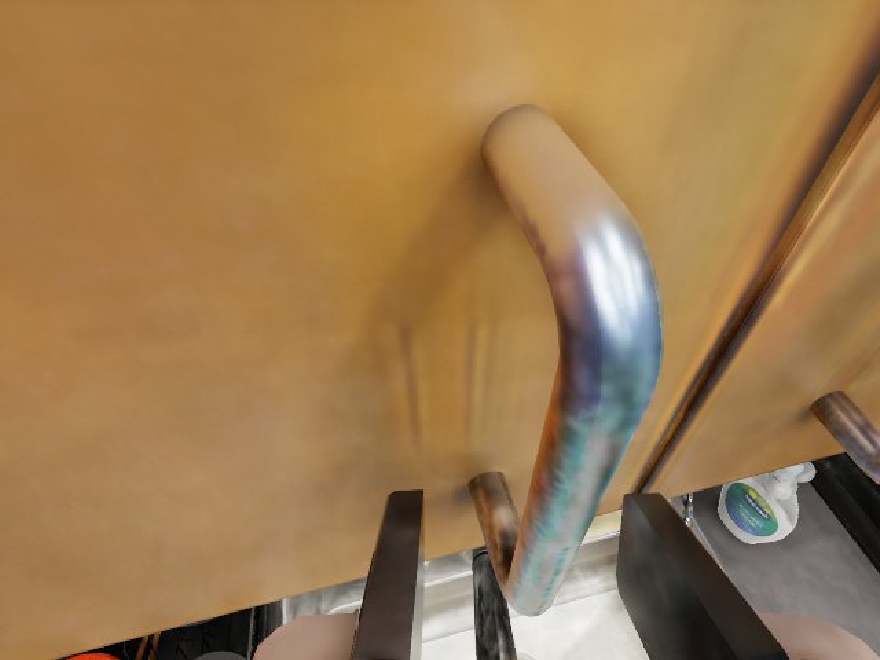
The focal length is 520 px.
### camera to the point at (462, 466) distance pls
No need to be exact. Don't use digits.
thirteen centimetres

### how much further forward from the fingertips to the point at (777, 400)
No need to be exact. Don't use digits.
five centimetres

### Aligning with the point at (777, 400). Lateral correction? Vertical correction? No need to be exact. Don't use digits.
right by eight centimetres, up by one centimetre

